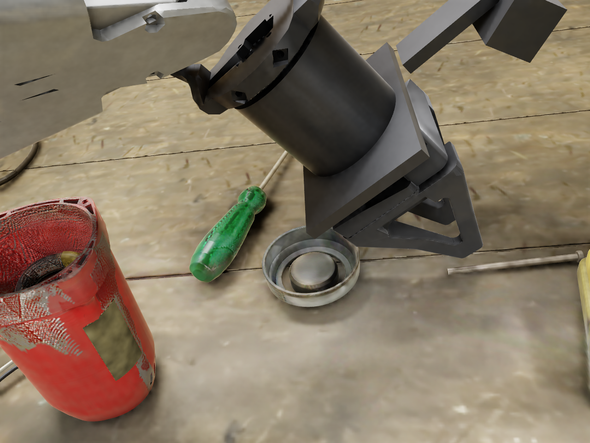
1. In this picture, how far from the camera is the long bolt at column 524, row 262? No need to be exact. Reply in plain English.
35 cm, roughly.
2. I'd like the distance from the camera to the green handled screwdriver at column 226, row 231. No need to be exact. Reply in plain English.
The depth is 38 cm.
3. Determine whether the surface at column 115, row 139 or the surface at column 240, row 29 is closer to the camera. Reply in plain English.
I'd say the surface at column 115, row 139.
4. Figure out the depth difference between the surface at column 504, row 288 and the closer surface at column 588, row 405
No need to be exact. Reply in plain English.
The surface at column 504, row 288 is farther by 6 cm.
5. Which is the closer of the two, the surface at column 50, row 51 or the surface at column 209, row 133? Reply in plain English.
The closer one is the surface at column 50, row 51.
6. Where along the depth axis is the surface at column 379, row 148, counting from the camera? No need to be exact. Reply in plain English.
The depth is 25 cm.
